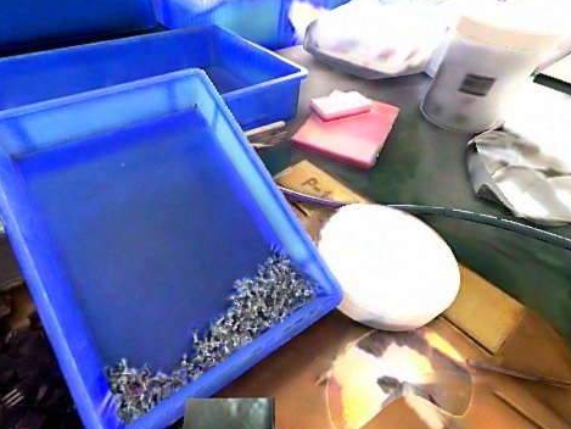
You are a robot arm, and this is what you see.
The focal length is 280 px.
The blue bin at pixel (122,219): less than 20 in from camera? Return a boolean.
true
Give me the direct distance from the spot at (291,356) to the blue bin at pixel (122,219). (Unit: inches) A rough figure will do.
~6 in
Between the round white lid at pixel (401,260) and the spot at (391,104), how much farther out is the latter (inches)? A rough figure will do.
~10 in
From where this photo was taken, how far away is the spot at (244,306) (inches)? A rough figure will do.
~8 in
Does the gap between the lens and the spot at (414,77) exceed 10 in? Return a boolean.
true
Tell me the distance from the viewpoint to the white plastic jar at pixel (496,77). (Unit: inches) A rough figure will do.
~14 in
Which of the two, the spot at (350,386) or the spot at (119,72), is further from the camera?
the spot at (119,72)
